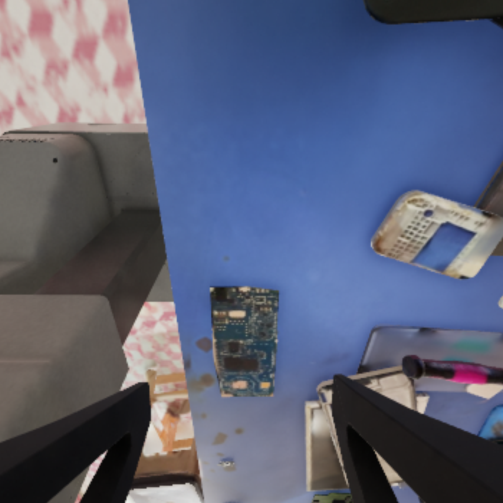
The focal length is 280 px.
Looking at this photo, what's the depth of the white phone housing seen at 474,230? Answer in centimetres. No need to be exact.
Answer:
17 centimetres
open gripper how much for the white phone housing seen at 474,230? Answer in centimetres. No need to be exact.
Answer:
5 centimetres
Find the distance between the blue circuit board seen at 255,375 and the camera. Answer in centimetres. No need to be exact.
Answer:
24 centimetres
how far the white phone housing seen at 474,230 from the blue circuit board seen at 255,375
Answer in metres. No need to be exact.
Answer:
0.19 metres
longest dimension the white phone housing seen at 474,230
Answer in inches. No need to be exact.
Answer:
3 inches
